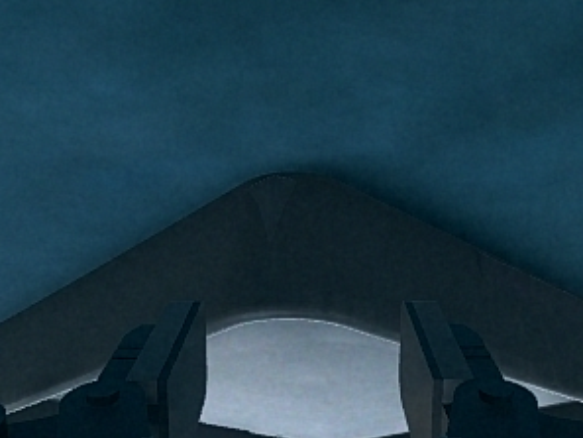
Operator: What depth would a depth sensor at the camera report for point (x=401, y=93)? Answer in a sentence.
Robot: The range from the camera to point (x=401, y=93) is 15.9 centimeters.
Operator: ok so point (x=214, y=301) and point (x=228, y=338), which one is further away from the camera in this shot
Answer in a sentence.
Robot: For point (x=214, y=301) versus point (x=228, y=338), the deeper object is point (x=228, y=338).
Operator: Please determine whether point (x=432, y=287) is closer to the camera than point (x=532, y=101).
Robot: No
